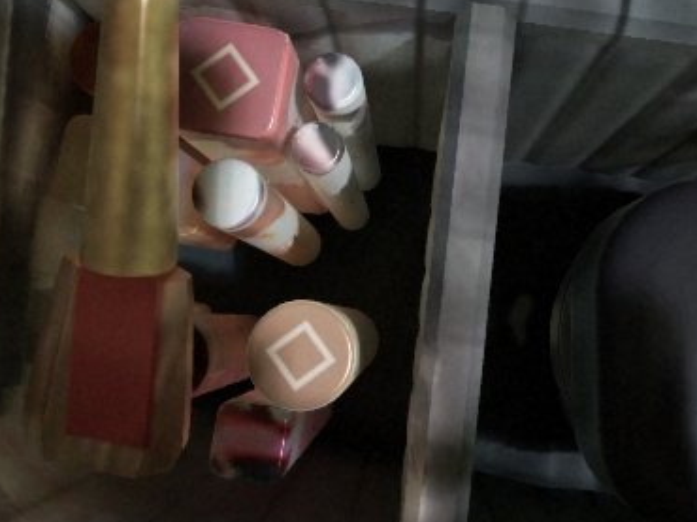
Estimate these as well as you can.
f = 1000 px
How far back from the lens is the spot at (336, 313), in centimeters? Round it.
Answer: 17 centimetres
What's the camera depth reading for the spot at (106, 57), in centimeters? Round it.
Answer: 15 centimetres
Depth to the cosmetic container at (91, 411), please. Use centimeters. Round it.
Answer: 16 centimetres
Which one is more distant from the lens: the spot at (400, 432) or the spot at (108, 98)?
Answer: the spot at (400, 432)
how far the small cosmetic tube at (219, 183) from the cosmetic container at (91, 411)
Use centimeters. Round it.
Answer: 4 centimetres
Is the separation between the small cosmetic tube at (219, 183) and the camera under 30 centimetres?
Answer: yes
